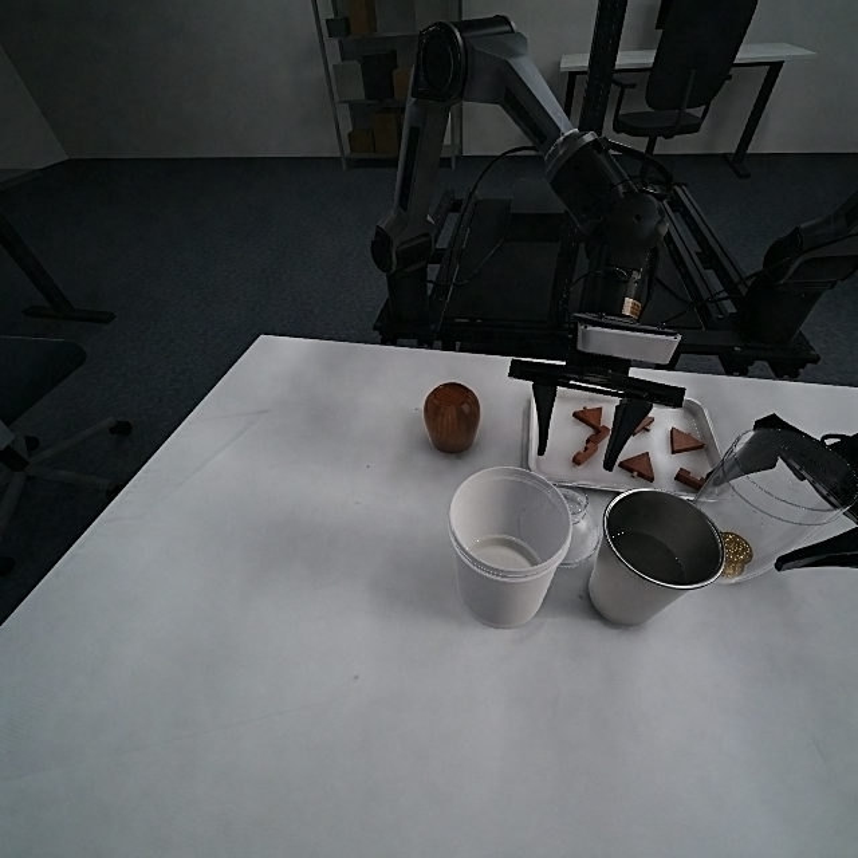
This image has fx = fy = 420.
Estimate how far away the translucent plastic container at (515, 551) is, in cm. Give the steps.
Actual size: about 15.7 cm
Edges: (510, 466), (510, 628)
Apparent size = 628 - 466 = 162 px
Distance from the camera = focal length * actual size / apparent size = 420 * 15.7 / 162 = 40.7 cm
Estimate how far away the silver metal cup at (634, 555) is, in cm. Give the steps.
Actual size: about 13.0 cm
Edges: (588, 584), (706, 513)
Apparent size = sqrt((706 - 588)^2 + (584 - 513)^2) = 138 px
Distance from the camera = focal length * actual size / apparent size = 420 * 13.0 / 138 = 39.6 cm
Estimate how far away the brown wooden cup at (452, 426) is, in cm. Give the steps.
Actual size: about 9.6 cm
Edges: (452, 382), (452, 454)
Apparent size = 454 - 382 = 72 px
Distance from the camera = focal length * actual size / apparent size = 420 * 9.6 / 72 = 56.0 cm
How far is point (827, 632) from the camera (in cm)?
38.8
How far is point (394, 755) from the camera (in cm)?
34.6
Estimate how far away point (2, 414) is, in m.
1.142
